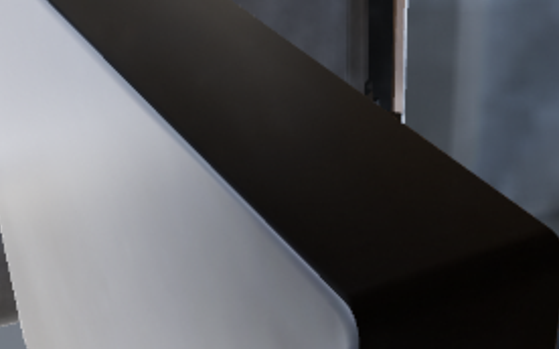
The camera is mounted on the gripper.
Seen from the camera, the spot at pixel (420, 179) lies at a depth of 4.2 inches.
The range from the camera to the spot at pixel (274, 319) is 4.2 inches.
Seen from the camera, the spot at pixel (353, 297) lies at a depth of 3.5 inches.
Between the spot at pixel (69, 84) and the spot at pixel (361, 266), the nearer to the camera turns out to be the spot at pixel (361, 266).
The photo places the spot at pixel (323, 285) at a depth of 3.7 inches.
